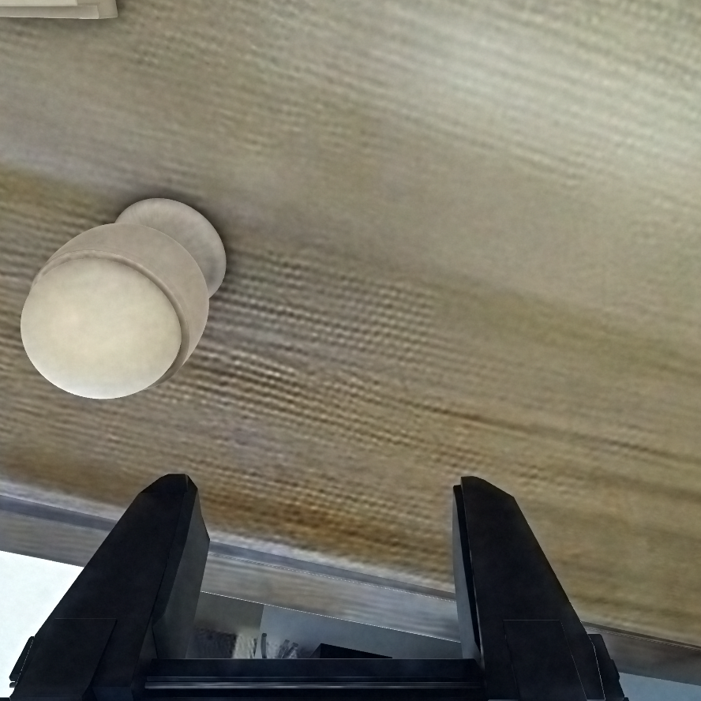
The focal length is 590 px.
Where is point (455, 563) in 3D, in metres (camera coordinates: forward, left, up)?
(0.127, -0.023, -0.047)

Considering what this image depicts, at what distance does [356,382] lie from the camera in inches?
9.81

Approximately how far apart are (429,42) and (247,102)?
61 mm

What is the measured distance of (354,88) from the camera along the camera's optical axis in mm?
191

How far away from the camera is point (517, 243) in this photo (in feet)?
0.703

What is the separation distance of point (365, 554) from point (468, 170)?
0.199 meters

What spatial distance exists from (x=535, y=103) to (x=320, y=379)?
13.1 cm

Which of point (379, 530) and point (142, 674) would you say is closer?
point (142, 674)

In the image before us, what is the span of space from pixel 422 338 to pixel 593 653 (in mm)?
156

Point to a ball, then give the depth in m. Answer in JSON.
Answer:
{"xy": [132, 332], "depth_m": 0.157}

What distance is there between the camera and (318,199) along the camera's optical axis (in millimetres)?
210

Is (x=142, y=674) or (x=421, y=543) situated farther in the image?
(x=421, y=543)

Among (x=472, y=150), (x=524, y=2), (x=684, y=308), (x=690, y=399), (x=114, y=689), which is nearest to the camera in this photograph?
(x=114, y=689)

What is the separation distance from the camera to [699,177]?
0.199 metres

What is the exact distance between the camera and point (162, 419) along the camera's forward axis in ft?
0.870

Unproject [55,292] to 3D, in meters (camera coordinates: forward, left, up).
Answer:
(0.155, 0.077, 0.015)

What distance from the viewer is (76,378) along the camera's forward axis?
0.158 meters

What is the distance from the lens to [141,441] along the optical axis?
0.273 metres

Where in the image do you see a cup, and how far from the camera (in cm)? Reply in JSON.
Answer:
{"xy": [166, 226], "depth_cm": 21.0}
